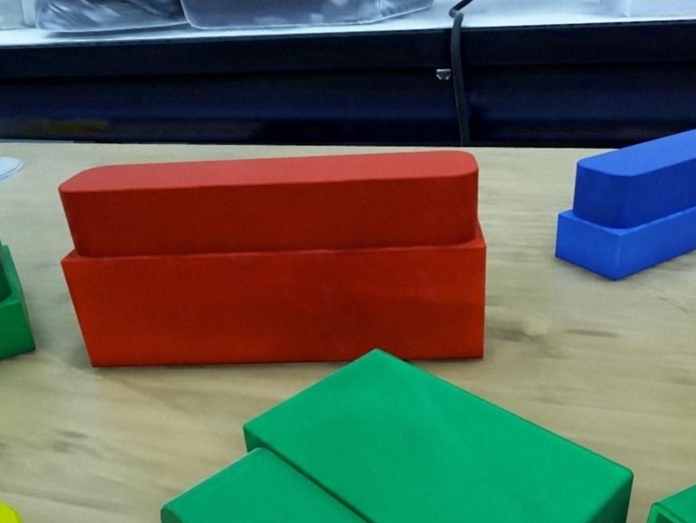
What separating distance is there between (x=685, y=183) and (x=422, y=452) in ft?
0.609

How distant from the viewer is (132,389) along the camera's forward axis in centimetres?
19.8

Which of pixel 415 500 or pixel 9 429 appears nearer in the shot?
pixel 415 500

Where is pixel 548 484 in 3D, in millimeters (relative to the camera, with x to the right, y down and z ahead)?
(34, 37, 105)

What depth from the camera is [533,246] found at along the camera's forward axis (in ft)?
0.909

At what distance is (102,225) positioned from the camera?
0.192 m

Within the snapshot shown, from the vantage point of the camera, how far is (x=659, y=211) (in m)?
0.242

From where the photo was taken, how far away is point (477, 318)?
0.193 metres

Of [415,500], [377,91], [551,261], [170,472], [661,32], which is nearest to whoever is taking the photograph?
[415,500]

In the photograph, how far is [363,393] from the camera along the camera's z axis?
133mm

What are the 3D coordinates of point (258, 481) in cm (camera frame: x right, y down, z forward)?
(-1.6, 3.9, 11.4)

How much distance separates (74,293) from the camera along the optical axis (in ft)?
0.657

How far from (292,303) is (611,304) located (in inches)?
4.49

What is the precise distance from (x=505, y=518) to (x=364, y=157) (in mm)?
127

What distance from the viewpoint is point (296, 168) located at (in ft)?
0.638

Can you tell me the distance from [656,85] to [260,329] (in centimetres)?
45.1

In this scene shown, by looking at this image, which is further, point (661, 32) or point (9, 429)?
point (661, 32)
